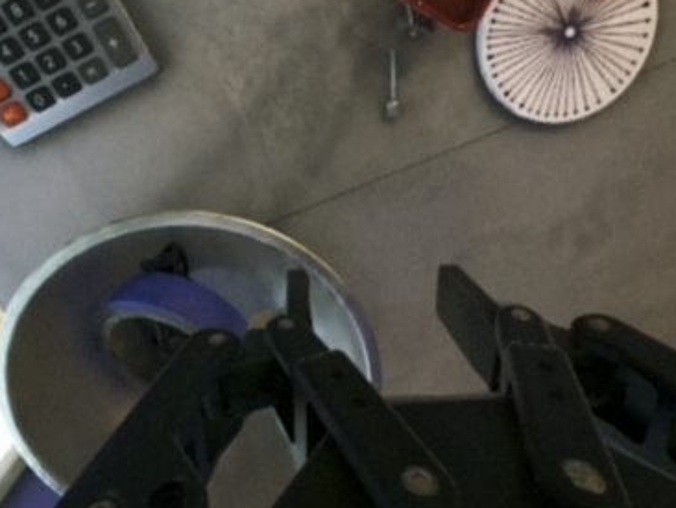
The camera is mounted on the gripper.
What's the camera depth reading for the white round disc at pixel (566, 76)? 10.0 in
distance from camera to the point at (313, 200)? 10.6 in
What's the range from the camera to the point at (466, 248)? 11.7 in
